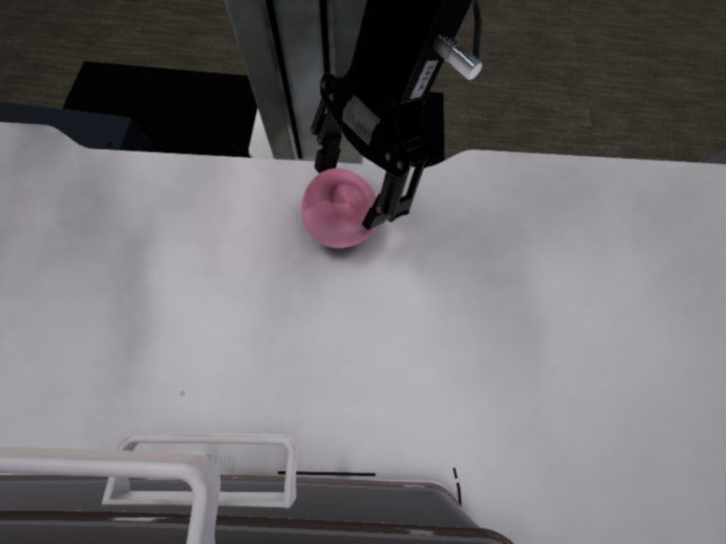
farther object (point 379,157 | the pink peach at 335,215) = The pink peach at 335,215.
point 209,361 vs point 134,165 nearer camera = Point 209,361.
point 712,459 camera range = 25.3cm.
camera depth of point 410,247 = 29.9cm.
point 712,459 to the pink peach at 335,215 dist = 34.9cm.
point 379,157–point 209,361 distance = 20.4cm.
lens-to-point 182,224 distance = 29.7cm.
